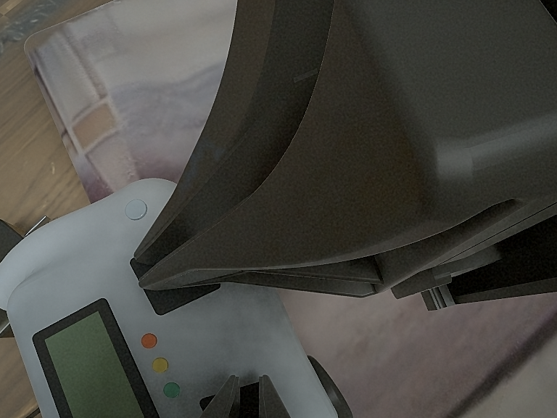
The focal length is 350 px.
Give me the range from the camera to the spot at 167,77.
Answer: Maybe 231 millimeters.
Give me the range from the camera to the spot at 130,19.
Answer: Maybe 243 millimeters.
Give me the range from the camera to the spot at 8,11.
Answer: Maybe 271 millimeters.
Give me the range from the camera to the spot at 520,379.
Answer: Maybe 206 millimeters.
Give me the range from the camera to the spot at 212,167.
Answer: Maybe 81 millimeters.
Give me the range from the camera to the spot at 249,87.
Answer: Maybe 64 millimeters.
